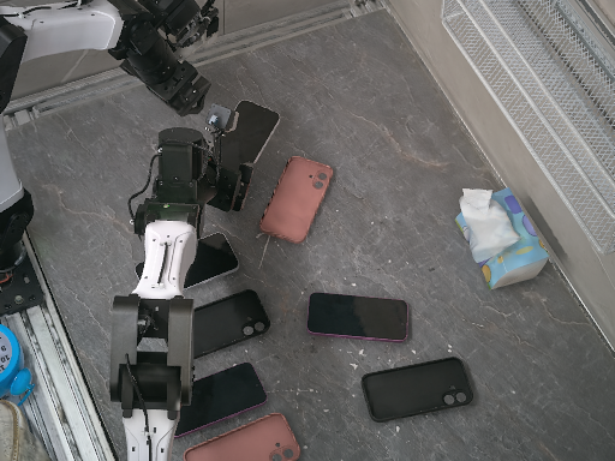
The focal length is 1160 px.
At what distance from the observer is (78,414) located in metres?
1.60

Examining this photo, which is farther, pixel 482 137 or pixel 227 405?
pixel 482 137

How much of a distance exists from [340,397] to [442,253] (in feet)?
0.95

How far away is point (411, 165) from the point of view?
1.86m

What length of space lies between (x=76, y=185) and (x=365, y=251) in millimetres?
463

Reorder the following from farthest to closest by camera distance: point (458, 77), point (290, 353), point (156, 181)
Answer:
point (458, 77) → point (290, 353) → point (156, 181)

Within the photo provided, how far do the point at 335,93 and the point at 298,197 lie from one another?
0.22 m

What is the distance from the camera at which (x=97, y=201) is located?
5.892ft

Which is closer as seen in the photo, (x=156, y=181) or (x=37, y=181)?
(x=156, y=181)

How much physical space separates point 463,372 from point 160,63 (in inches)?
24.49

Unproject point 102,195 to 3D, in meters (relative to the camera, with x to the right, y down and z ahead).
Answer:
(-0.318, -0.055, 1.802)

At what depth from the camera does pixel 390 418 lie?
161.2cm

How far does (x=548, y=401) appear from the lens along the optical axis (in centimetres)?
165.1

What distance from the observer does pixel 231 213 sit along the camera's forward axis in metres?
1.80

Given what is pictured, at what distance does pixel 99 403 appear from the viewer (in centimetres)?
161.5

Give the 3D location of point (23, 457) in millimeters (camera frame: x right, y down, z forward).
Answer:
(-375, 300, 1530)

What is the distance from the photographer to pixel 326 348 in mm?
1678
